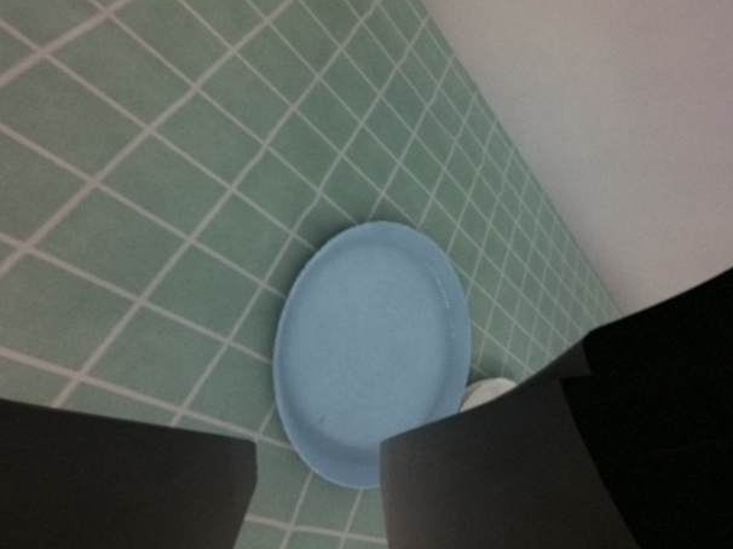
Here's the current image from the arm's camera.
Along the tool axis, the light blue plate at (363, 351) sits beyond the tool tip by 5 inches.
The lateral offset of the point at (577, 91) from the gripper fingertips is 10 inches to the right.
Before approaching the point at (448, 81), the arm must first move 5 inches to the right and 9 inches up.
Expressed in the hand's own frame, the displacement to the point at (109, 116) is 4 inches to the left, 5 inches up and 3 inches forward.
The light blue plate at (363, 351) is positioned to the gripper's right.
